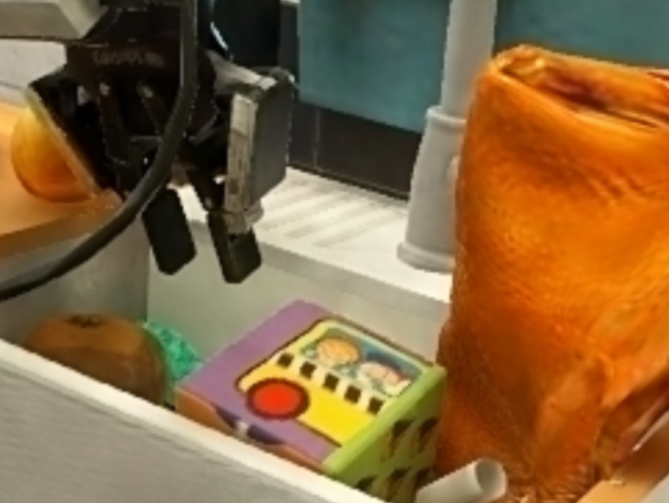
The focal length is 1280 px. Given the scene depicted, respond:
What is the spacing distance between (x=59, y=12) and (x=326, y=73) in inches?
10.96

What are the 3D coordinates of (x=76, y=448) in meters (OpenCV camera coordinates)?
(-0.101, 0.078, 0.518)

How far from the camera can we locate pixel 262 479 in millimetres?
460

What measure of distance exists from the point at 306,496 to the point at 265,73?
191 millimetres

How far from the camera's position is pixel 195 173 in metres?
0.58

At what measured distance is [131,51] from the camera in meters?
0.56

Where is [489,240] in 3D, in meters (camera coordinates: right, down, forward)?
(0.060, -0.004, 0.487)

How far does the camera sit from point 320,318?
52.9 centimetres

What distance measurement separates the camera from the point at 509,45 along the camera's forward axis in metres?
0.63

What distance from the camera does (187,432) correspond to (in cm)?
48.4

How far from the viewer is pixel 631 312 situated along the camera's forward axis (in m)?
0.43

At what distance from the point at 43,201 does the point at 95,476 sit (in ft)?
0.68

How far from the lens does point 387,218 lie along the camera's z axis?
70.8cm
